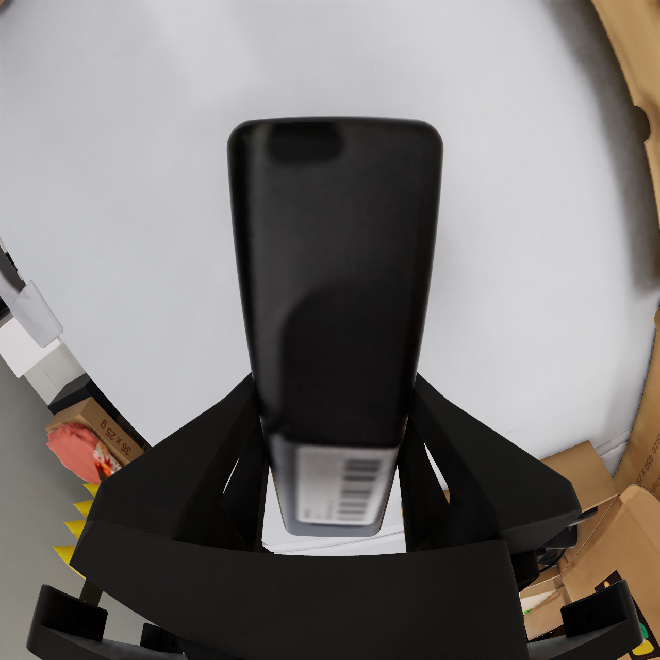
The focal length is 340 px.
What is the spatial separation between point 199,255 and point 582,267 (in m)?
0.235

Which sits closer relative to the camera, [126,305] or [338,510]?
[338,510]

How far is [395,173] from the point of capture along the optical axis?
0.057m

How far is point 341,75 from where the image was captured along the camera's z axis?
12.8 cm

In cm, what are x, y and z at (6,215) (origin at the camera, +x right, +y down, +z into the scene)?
(-23.4, -8.3, 15.3)

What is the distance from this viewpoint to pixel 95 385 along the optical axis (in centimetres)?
120.9

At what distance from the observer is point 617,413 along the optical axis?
0.789 ft

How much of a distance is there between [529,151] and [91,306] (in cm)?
28.6

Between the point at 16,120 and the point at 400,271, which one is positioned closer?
the point at 400,271

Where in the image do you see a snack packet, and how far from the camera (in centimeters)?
[74,438], 101.9 centimeters

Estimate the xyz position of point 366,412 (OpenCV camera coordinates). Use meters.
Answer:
(0.010, 0.022, 0.087)

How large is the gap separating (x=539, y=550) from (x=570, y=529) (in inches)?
2.17

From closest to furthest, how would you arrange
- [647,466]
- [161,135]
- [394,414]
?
[394,414] → [161,135] → [647,466]

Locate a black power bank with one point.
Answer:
(334,348)

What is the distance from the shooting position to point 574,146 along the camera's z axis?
13.5 centimetres

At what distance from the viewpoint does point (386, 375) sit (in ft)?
0.265

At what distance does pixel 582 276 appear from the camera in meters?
0.175

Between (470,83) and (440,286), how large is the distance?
4.47 inches

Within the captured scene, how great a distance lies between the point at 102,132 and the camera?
135 millimetres
